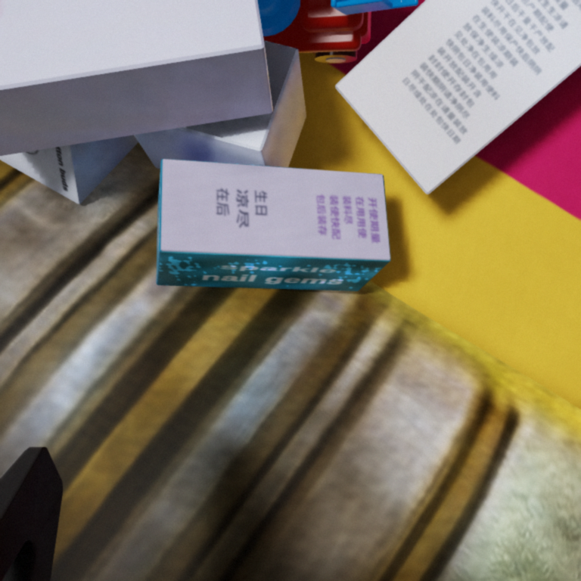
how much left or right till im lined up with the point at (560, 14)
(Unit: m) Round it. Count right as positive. +0.06
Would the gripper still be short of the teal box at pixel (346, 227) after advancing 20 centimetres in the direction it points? nope
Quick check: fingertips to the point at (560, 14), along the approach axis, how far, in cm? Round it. 11
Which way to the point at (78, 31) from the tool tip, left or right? left
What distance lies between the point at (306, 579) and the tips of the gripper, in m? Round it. 0.08
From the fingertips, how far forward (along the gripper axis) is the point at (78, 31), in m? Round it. 0.08
